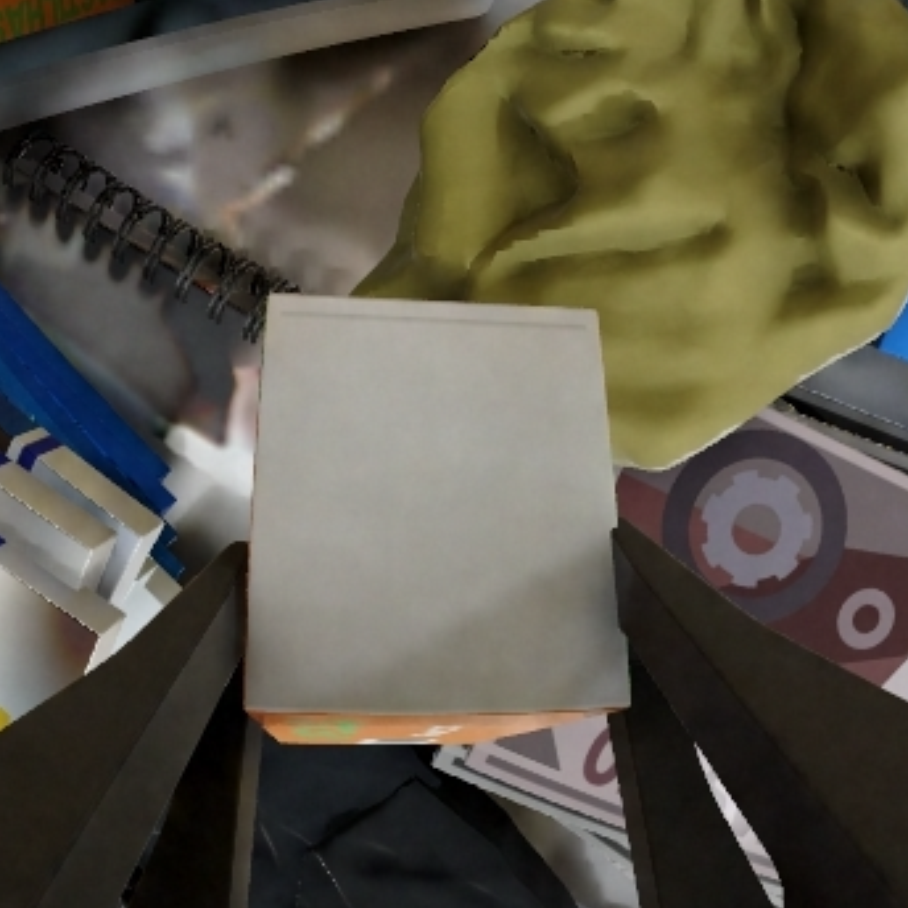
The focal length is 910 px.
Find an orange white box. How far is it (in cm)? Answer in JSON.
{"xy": [415, 521], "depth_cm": 10.1}
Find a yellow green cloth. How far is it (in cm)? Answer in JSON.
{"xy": [650, 180], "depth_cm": 19.6}
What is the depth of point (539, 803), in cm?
22.9
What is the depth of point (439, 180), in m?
0.22
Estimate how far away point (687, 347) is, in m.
0.19
